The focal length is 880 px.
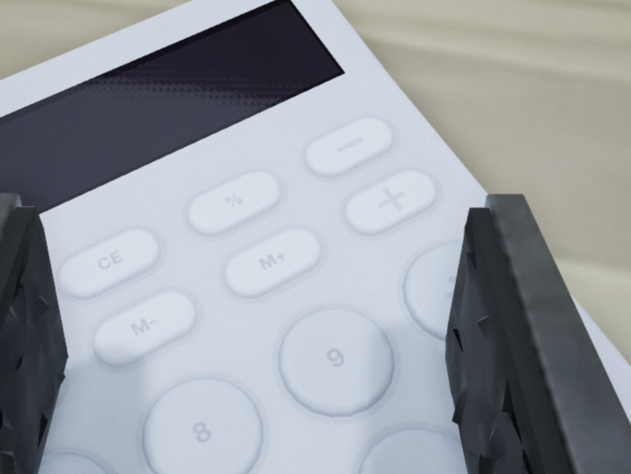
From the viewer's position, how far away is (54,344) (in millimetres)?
101

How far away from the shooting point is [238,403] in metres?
0.114

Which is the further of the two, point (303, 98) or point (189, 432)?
point (303, 98)

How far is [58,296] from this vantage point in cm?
12.2

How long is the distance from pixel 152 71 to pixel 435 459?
7.4cm

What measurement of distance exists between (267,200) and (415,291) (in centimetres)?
2.5

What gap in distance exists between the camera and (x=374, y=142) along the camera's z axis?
0.135m

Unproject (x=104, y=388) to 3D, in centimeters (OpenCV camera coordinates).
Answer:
(-2.8, 2.0, 11.5)

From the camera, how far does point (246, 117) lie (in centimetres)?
13.7

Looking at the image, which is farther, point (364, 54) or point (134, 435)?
point (364, 54)

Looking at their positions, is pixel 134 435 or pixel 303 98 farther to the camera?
pixel 303 98

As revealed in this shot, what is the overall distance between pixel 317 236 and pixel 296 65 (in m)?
0.032

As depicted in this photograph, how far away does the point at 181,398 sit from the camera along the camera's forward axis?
4.48 inches

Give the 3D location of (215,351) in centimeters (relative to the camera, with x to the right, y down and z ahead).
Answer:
(-1.3, 1.5, 11.8)

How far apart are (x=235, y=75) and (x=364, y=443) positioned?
0.062 meters

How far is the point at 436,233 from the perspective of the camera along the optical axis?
128 mm

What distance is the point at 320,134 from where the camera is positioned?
5.37 inches

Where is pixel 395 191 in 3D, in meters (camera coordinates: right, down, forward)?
(0.012, -0.007, 0.130)

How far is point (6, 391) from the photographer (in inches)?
3.31

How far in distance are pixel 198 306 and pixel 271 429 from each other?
20 mm

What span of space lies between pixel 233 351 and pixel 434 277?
3.0 cm
